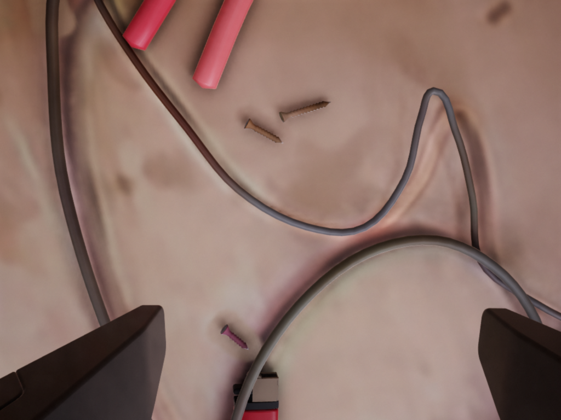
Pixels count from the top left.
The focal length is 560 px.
[request] distance from camera to the brown screw at (x=303, y=110)?
[reply] 29 cm
[request] So how far away from us is the stray screw at (x=261, y=130) in this picture?
[reply] 29 cm
[request] How far is the power cord at (x=496, y=270) from me, looking through this camera?
[reply] 30 cm
[request] Pixel (x=522, y=383) closer than 3.8 cm to the lens?
[reply] no
